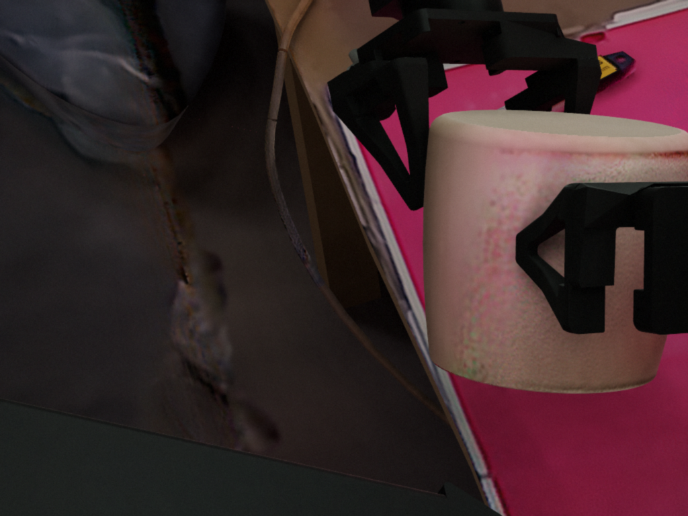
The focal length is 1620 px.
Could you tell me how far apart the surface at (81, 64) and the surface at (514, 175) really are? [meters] about 1.39 m
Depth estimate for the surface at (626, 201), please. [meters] about 0.72 m
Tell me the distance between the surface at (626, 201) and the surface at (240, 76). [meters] about 1.60 m
